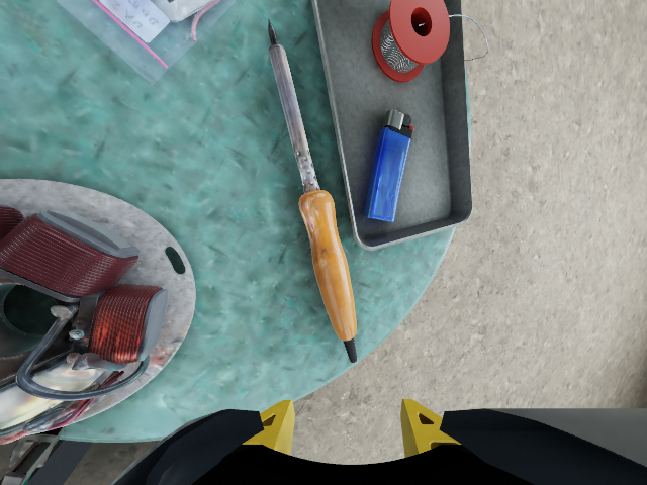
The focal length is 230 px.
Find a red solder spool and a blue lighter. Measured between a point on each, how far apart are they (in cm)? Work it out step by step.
Red solder spool: at (400, 60), depth ≈ 15.9 cm
Blue lighter: at (390, 172), depth ≈ 17.2 cm
Gap across the image ≈ 7.4 cm
Depth gap = 17.2 - 15.9 = 1.3 cm
Total distance = √(gap across the image² + depth gap²) = √(7.4² + 1.3²) = 7.5 cm
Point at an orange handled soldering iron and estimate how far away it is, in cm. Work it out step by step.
Pixel: (338, 291)
Edges: (274, 28), (354, 362)
Size in pixels = √((354 - 274)² + (362 - 28)²) = 343 px
Real size ≈ 22.9 cm
Distance = focal length × real size / size in pixels = 230 × 22.9 / 343 = 15.4 cm
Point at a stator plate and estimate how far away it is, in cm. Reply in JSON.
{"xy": [4, 248], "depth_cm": 8.8}
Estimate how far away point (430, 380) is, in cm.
89.3
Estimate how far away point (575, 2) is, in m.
0.868
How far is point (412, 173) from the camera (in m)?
0.191
